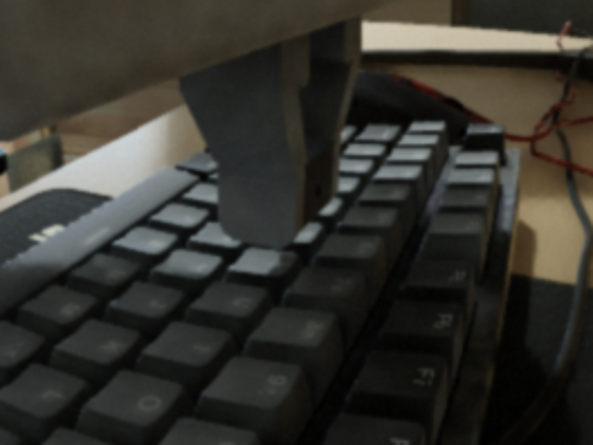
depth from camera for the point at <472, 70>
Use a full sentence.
From where the picture was taken, the point at <472, 70> is about 0.557 metres away.
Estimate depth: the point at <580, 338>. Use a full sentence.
The estimated depth of the point at <580, 338> from the camera is 0.183 metres.
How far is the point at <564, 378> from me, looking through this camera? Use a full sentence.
The camera sees the point at <564, 378> at a depth of 0.161 metres.
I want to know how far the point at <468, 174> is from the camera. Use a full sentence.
The picture puts the point at <468, 174> at a depth of 0.203 metres.
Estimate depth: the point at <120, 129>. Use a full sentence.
The camera's distance to the point at <120, 129> comes out to 1.999 metres.
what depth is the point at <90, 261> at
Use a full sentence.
Looking through the camera, the point at <90, 261> is about 0.164 metres away.
